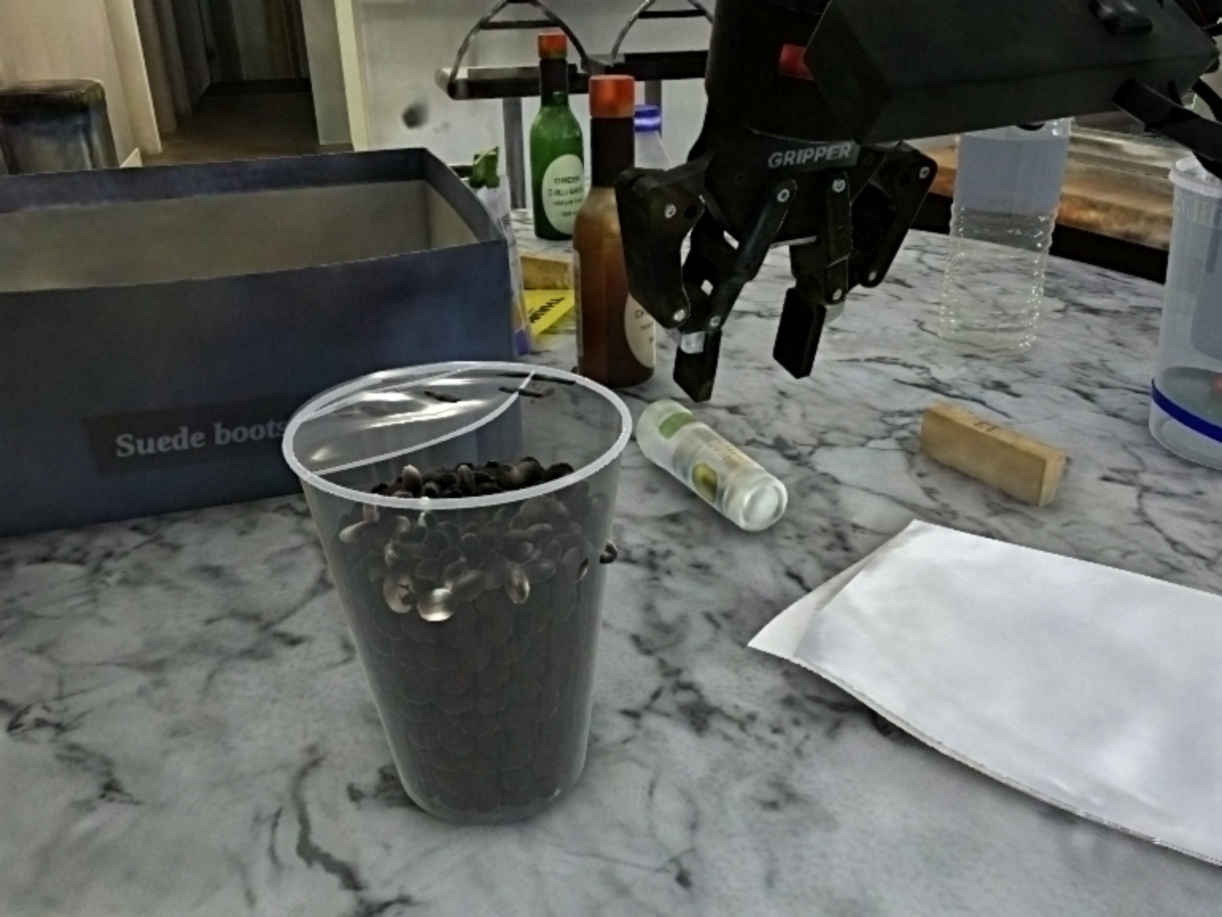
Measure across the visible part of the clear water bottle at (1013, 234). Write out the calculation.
Physical span ~ 6.1 cm
Opposite edges: (950, 226), (1051, 240)
Span in the image = sqrt((1051 - 950)**2 + (240 - 226)**2) = 102 px
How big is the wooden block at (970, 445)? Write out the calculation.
Physical span ~ 7.6 cm
Opposite edges: (921, 425), (1061, 483)
Span in the image = sqrt((1061 - 921)**2 + (483 - 425)**2) = 152 px
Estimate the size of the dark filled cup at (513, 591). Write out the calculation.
Physical span ~ 13.7 cm
Opposite edges: (431, 363), (579, 775)
Span in the image = sqrt((579 - 431)**2 + (775 - 363)**2) = 438 px
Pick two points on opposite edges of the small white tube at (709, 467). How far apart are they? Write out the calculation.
Physical span ~ 2.8 cm
Opposite edges: (692, 490), (728, 442)
Span in the image = sqrt((728 - 692)**2 + (490 - 442)**2) = 60 px
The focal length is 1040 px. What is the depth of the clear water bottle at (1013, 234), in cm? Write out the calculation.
Distance = focal length * physical span / span in the image = 1040 * 6.1 / 102 = 62.2 cm
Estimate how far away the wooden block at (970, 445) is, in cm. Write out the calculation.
Distance = focal length * physical span / span in the image = 1040 * 7.6 / 152 = 52.0 cm
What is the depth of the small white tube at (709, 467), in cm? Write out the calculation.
Distance = focal length * physical span / span in the image = 1040 * 2.8 / 60 = 48.5 cm
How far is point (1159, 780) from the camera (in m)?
0.33
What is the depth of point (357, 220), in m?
0.73
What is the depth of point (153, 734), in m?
0.36
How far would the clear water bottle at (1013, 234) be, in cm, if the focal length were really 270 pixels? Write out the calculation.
Distance = focal length * physical span / span in the image = 270 * 6.1 / 102 = 16.1 cm
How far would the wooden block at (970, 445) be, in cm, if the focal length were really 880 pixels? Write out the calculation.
Distance = focal length * physical span / span in the image = 880 * 7.6 / 152 = 44.0 cm
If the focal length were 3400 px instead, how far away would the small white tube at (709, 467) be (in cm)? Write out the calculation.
Distance = focal length * physical span / span in the image = 3400 * 2.8 / 60 = 158.7 cm
